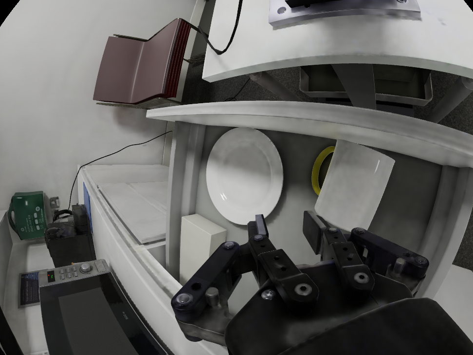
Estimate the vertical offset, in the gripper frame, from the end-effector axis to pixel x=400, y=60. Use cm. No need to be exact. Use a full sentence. For the arm to point straight at pixel x=400, y=60, its up/down shift in the end effector's frame is 19 cm up.
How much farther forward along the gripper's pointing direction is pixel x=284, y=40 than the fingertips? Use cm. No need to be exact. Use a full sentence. Depth-wise, along the approach, pixel x=284, y=40 lies in front of the fingers by 16 cm.
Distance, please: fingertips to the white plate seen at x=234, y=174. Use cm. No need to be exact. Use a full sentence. The straight-line distance between the gripper tips and the white plate seen at x=234, y=174 is 25 cm.
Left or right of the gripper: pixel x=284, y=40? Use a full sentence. To center on pixel x=284, y=40, the arm must translate right.
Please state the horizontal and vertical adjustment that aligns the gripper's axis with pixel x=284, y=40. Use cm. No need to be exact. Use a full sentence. The alignment correction needed for pixel x=284, y=40 in the gripper frame is 4 cm to the right and 24 cm up.
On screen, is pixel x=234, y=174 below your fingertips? No.
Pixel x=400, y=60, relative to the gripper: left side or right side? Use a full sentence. Relative to the gripper, pixel x=400, y=60 is on the right.
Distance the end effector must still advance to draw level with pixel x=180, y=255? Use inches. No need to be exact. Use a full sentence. Pixel x=180, y=255 lies ahead of the gripper tips, along the gripper axis, by 11 in.
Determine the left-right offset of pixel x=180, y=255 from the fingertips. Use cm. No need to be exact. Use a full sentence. Lining my fingers up with pixel x=180, y=255 takes a sideways move of 19 cm to the left.
